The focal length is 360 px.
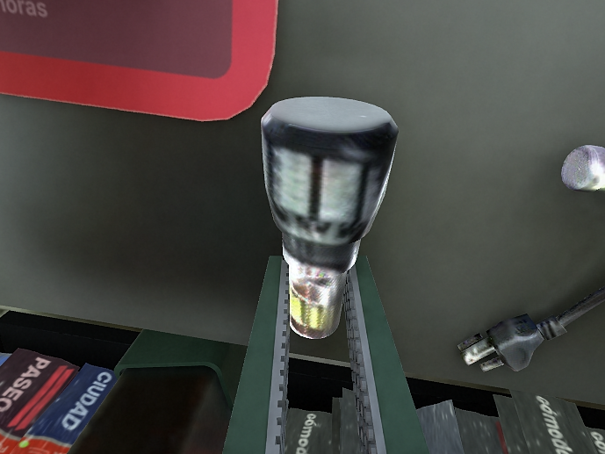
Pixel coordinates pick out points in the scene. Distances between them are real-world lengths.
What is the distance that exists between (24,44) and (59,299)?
136 millimetres

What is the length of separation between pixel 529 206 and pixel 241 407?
142mm

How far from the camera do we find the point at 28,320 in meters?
1.643

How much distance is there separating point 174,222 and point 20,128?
80mm

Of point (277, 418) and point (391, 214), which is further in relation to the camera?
point (391, 214)

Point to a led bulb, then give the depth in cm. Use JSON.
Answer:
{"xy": [350, 151], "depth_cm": 8.4}

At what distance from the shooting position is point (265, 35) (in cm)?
13.4

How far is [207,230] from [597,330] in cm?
20.1

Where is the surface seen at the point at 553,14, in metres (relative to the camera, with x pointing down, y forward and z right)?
(-0.074, 0.123, 0.088)

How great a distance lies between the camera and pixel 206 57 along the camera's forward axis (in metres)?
0.140

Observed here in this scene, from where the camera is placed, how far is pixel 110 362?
164.4 cm

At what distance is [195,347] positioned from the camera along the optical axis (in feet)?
1.528

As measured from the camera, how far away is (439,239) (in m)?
0.166

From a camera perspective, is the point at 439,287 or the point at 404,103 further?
the point at 439,287

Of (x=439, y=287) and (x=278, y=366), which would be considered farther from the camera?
(x=439, y=287)

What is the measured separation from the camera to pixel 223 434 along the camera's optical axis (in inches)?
17.96

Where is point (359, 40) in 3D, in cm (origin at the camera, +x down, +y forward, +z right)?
(-7.0, 13.3, 2.2)

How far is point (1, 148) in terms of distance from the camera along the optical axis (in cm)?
17.2
